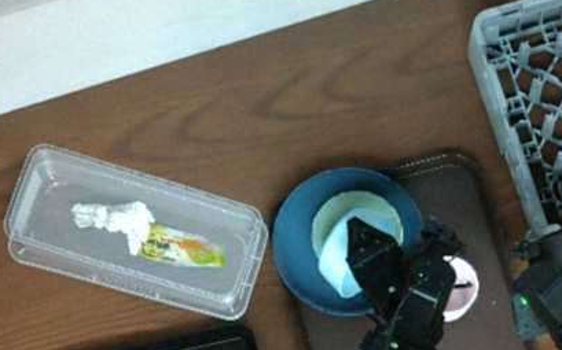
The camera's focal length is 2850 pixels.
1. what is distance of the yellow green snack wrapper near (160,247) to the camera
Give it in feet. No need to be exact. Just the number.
12
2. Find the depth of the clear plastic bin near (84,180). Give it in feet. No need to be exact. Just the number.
12
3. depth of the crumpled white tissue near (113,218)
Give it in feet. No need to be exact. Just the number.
12
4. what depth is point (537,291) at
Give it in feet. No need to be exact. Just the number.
11
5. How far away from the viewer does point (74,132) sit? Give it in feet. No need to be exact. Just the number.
13
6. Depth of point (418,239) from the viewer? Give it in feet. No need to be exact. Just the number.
12
